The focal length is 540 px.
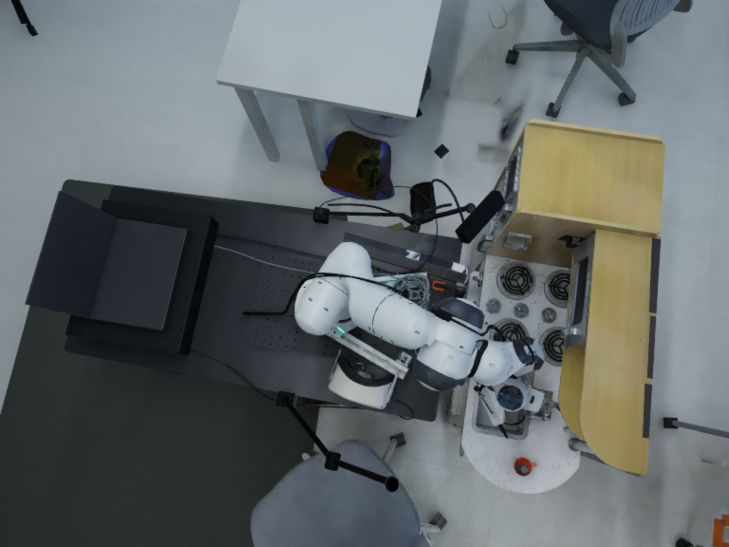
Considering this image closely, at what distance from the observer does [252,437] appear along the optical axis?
7.685 ft

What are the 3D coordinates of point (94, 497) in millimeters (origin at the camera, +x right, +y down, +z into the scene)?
(-1153, 955, 2310)

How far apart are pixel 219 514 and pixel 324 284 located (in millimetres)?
1468

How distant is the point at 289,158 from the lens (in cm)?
262.8

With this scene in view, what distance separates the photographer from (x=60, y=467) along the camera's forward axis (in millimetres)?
2341

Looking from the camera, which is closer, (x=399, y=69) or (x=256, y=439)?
(x=399, y=69)

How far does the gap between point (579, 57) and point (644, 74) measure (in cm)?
41.1

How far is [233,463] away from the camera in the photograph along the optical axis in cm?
232.1

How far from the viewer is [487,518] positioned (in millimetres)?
2243

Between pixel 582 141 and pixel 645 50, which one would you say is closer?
pixel 582 141

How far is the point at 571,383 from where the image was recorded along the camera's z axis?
5.151 ft

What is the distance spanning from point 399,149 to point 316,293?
4.865 ft

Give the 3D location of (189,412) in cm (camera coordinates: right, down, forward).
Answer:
(-76.9, 61.0, 237.4)

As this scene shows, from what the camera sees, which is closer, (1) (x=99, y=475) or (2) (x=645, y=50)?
(1) (x=99, y=475)

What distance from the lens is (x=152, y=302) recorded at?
1.673 m

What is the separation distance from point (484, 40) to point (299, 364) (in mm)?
1960

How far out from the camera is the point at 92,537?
89.56 inches
